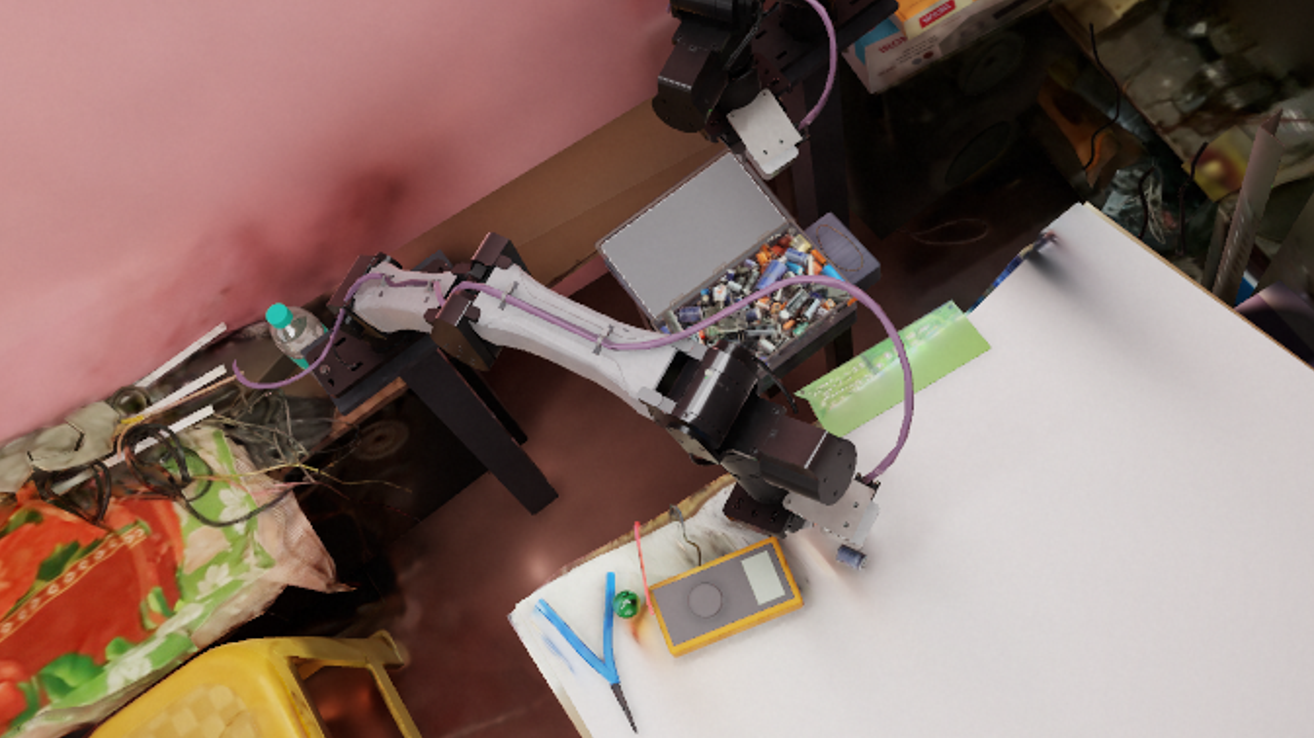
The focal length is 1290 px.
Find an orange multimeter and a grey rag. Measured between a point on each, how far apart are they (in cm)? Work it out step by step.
Orange multimeter: at (696, 612), depth ≈ 121.7 cm
Grey rag: at (18, 471), depth ≈ 183.5 cm
Difference in the image plane ≈ 92.5 cm
Depth difference = 183.5 − 121.7 = 61.8 cm
Distance = √(difference in the image plane² + depth difference²) = √(92.5² + 61.8²) = 111.2 cm
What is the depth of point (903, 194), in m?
2.097
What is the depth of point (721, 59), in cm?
127.9
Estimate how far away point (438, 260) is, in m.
1.529
